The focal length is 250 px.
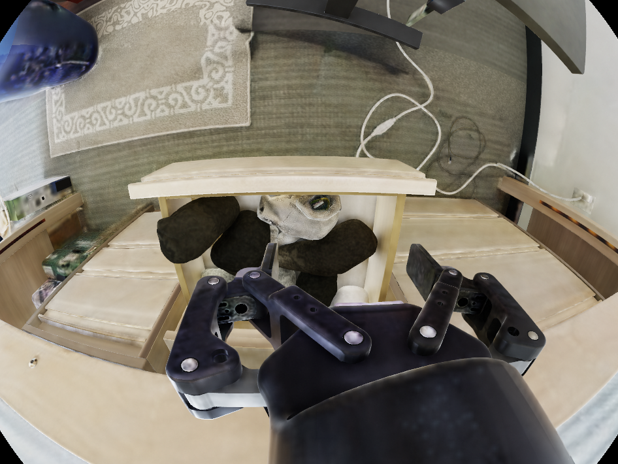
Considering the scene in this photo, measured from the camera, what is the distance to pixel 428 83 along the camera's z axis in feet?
2.534

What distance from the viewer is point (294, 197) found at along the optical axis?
13.82 inches

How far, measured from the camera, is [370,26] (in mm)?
614

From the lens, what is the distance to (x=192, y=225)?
289 millimetres

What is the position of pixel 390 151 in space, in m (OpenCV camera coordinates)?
(0.310, -0.306, 0.896)

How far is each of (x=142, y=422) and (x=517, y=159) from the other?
1475 millimetres

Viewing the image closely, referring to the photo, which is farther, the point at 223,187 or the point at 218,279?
the point at 223,187

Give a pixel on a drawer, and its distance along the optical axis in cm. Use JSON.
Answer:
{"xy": [104, 297], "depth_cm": 41.6}

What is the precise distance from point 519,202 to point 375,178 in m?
1.150

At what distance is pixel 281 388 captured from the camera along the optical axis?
60 mm

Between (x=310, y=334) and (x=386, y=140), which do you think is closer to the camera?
(x=310, y=334)

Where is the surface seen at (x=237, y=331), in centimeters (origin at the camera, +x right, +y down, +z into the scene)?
(-11.9, 16.4, 38.6)

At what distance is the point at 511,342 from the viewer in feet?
0.219

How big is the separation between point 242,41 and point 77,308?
0.934 m

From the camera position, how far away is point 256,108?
2.663ft

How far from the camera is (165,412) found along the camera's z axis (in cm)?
14.5

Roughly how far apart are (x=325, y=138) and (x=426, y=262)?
81.8 centimetres

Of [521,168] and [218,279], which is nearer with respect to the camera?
[218,279]
